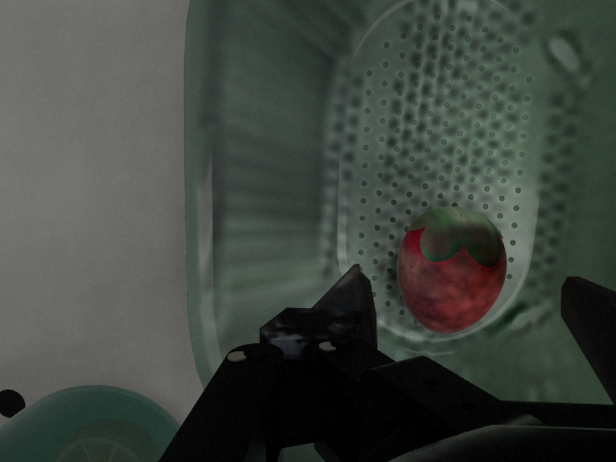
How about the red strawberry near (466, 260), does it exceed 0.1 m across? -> No.
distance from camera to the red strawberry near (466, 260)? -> 0.200 m.
